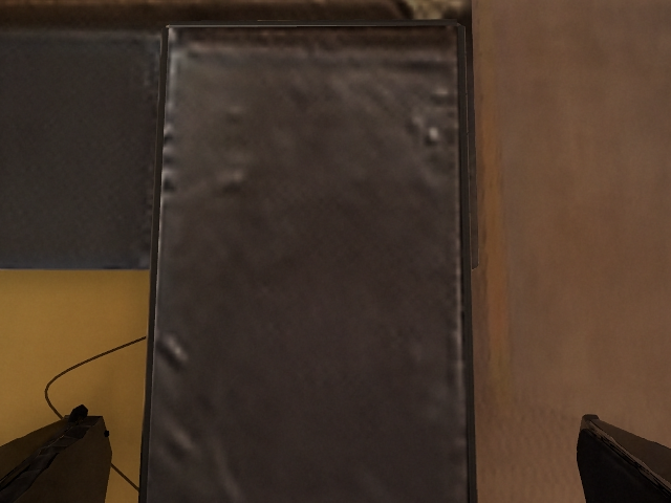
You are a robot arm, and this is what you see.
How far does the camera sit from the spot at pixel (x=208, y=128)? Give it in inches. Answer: 3.3
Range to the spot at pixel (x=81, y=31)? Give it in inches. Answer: 3.6
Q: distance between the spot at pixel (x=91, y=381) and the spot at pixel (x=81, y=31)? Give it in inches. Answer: 1.8
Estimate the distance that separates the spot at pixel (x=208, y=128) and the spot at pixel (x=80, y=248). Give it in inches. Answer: 0.9
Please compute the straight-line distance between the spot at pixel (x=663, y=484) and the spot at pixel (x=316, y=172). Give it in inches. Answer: 1.9
